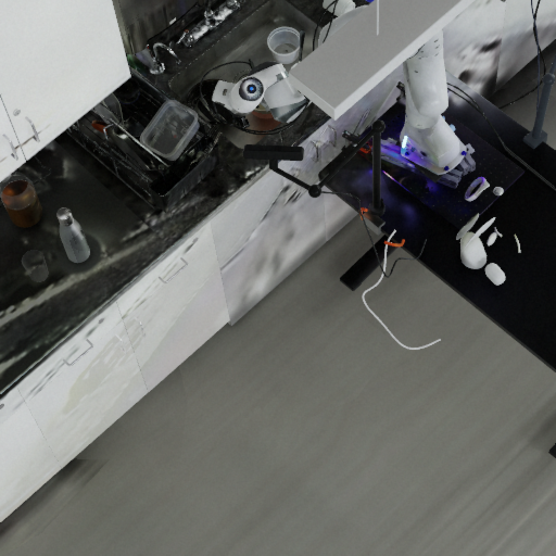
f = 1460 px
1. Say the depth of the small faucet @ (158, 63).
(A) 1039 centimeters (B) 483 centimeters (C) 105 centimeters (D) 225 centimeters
B
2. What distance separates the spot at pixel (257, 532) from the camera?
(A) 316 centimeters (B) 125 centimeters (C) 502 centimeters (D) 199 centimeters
C
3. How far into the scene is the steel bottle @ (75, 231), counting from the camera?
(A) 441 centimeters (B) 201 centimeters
A
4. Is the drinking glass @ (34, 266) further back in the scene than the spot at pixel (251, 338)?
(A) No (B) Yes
A
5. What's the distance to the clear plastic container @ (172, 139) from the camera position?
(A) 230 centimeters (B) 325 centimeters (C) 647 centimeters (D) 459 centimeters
D
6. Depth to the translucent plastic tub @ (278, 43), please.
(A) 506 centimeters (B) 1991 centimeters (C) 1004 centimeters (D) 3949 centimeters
A
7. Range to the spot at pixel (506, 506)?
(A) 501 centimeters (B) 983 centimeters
A
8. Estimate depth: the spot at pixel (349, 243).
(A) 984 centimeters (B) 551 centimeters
B
